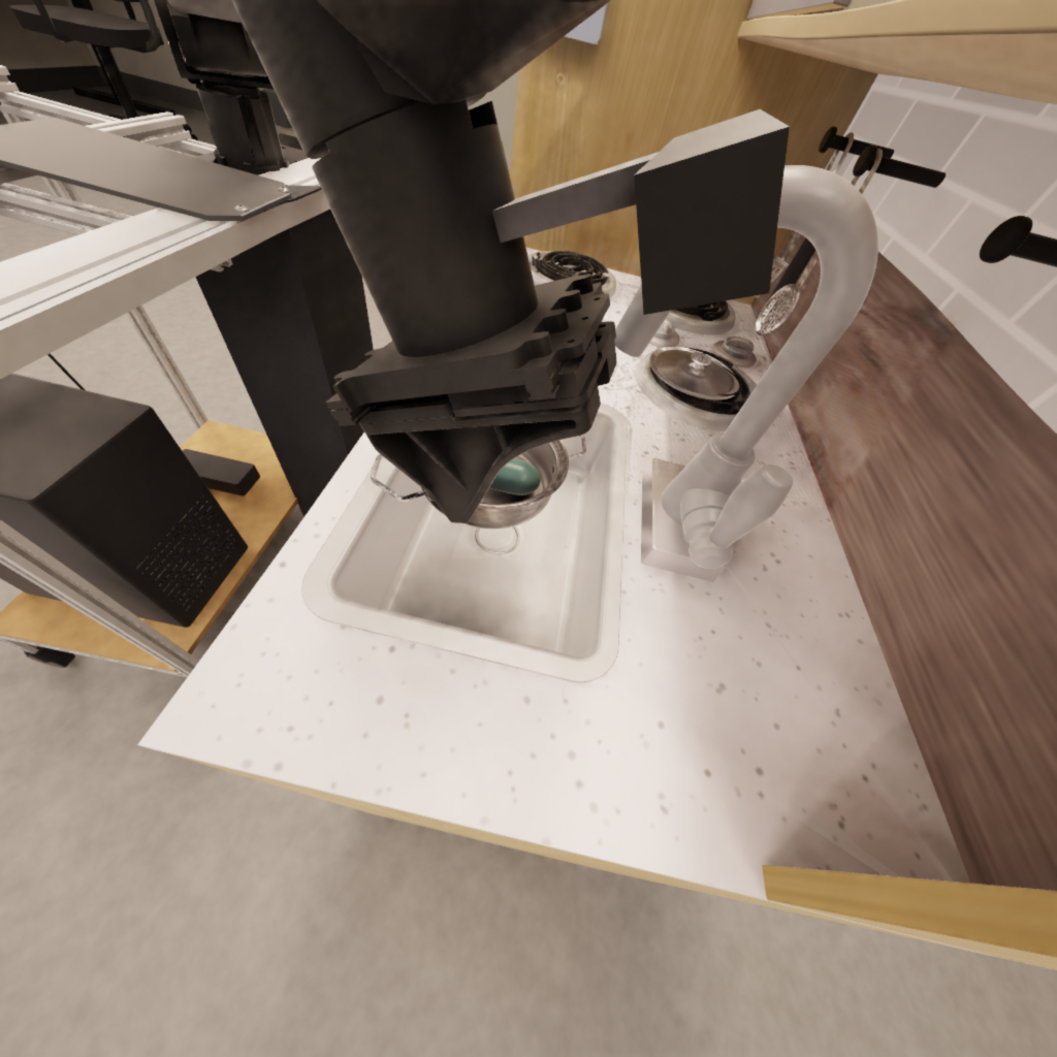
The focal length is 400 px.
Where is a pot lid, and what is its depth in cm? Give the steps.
Location: (674, 360)
Edge pixels: (649, 358), (738, 388)
Apparent size = sqrt((738 - 649)^2 + (388 - 358)^2) = 94 px
True size: about 9.4 cm
Depth = focal length * true size / apparent size = 400 * 9.4 / 94 = 40.0 cm
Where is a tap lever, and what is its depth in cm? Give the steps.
Location: (743, 503)
Edge pixels: (712, 542), (786, 469)
Apparent size = sqrt((786 - 712)^2 + (542 - 469)^2) = 104 px
True size: about 5.4 cm
Depth = focal length * true size / apparent size = 400 * 5.4 / 104 = 20.8 cm
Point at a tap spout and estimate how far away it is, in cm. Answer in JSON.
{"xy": [832, 215], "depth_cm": 15.0}
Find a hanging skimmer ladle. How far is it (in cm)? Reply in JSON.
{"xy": [773, 302], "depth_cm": 40.1}
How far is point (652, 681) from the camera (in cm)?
22.4
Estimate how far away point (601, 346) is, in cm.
14.8
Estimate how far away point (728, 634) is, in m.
0.250
